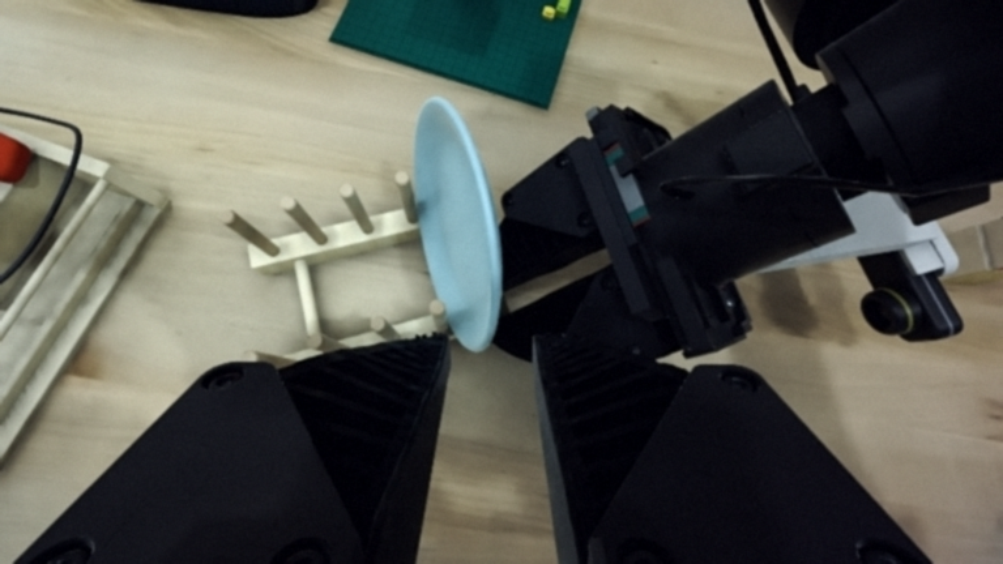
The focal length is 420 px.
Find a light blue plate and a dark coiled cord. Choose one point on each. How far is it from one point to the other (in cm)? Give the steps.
Light blue plate: pixel (466, 219), depth ≈ 18.6 cm
Dark coiled cord: pixel (76, 152), depth ≈ 20.0 cm
Difference in the image plane ≈ 19.2 cm
Depth difference = 20.0 − 18.6 = 1.4 cm
Distance = √(difference in the image plane² + depth difference²) = √(19.2² + 1.4²) = 19.3 cm
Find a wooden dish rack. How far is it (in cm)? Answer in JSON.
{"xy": [391, 227], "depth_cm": 24.4}
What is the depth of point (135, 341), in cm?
23.2
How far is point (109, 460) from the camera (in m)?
0.217
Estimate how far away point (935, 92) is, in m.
0.100
